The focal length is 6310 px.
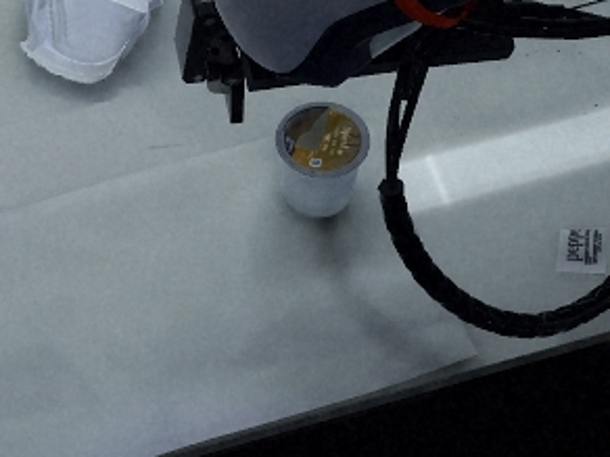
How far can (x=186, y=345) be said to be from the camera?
3.297 m

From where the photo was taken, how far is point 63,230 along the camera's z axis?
3.341m

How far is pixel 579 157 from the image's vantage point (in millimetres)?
3375

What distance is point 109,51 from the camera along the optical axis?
3.400 metres

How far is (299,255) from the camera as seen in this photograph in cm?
333.4

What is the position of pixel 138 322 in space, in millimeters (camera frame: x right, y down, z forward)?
(-87, 49, 3307)

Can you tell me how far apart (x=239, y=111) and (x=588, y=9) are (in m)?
0.251

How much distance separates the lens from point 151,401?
3.276 metres

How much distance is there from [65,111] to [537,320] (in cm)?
38.2

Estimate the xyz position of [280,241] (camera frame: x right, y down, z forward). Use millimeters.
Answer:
(-13, 7, 3339)

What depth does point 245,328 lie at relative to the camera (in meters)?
3.305

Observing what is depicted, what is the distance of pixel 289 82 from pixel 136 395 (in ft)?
0.792

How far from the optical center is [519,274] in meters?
3.332
